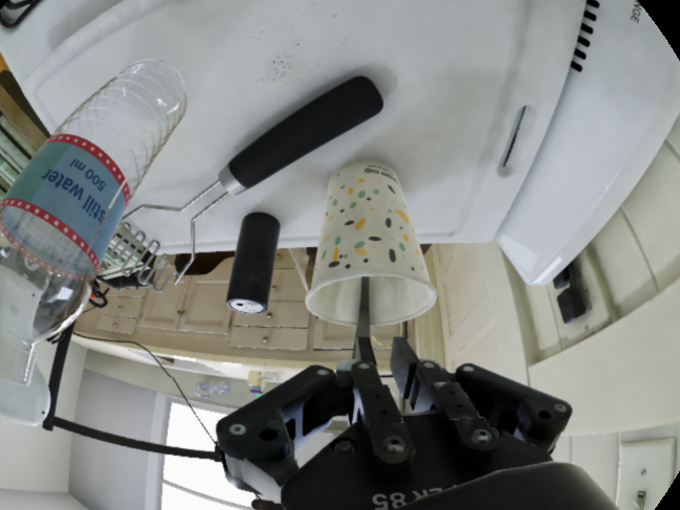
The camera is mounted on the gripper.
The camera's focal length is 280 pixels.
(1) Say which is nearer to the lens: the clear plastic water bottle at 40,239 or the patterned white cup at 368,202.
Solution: the clear plastic water bottle
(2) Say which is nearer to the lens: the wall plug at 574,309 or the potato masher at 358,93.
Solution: the potato masher
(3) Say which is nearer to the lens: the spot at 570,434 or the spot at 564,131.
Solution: the spot at 564,131
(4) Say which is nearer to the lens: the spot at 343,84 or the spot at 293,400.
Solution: the spot at 293,400
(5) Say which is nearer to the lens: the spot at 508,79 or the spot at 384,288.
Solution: the spot at 508,79
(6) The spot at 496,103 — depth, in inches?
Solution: ~6.5 inches
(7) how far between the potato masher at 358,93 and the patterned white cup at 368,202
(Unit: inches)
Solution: ~2.8 inches
